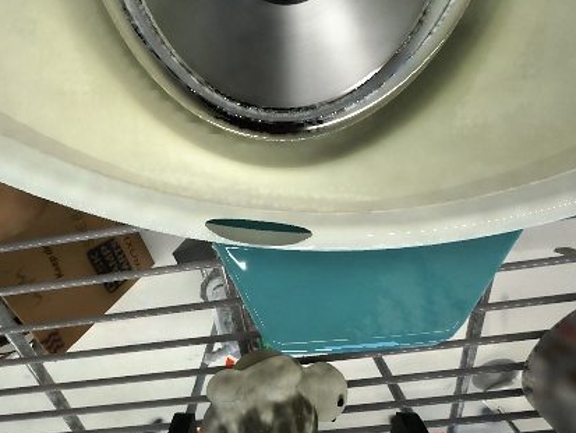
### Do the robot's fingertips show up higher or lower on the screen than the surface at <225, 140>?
In the image, the robot's fingertips appear lower than the surface at <225, 140>.

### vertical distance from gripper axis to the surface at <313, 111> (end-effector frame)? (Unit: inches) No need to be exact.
Should be 5 inches up.

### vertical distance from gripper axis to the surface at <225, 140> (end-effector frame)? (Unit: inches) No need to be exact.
Should be 4 inches up.

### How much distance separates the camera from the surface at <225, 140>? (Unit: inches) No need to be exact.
Close to 3 inches.

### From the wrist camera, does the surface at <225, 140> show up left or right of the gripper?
Left.

